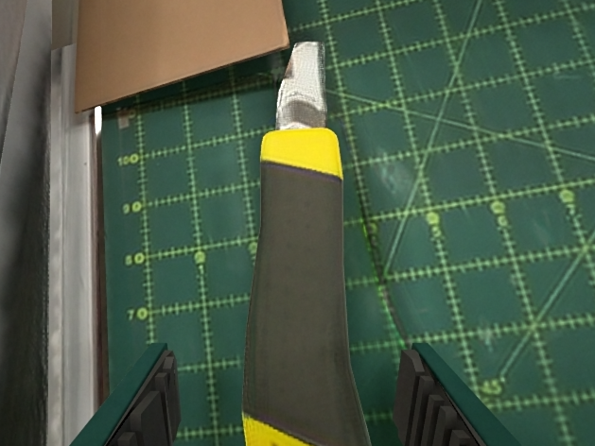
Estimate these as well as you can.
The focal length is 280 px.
Q: which is deeper the spot at pixel x=475, y=443 or the spot at pixel x=462, y=103
A: the spot at pixel x=462, y=103
Q: Determine whether the spot at pixel x=540, y=235 is located at a distance greater than 48mm from the camera. True or false?
A: true
Q: What's the depth to the spot at pixel x=223, y=95?
A: 143mm
Q: Tell me how far into the scene the spot at pixel x=278, y=192 sits, measured from the camera.
A: 103mm
Q: In three-dimensional space, how far apart are the spot at pixel x=462, y=103 and the spot at pixel x=289, y=202?
A: 92mm
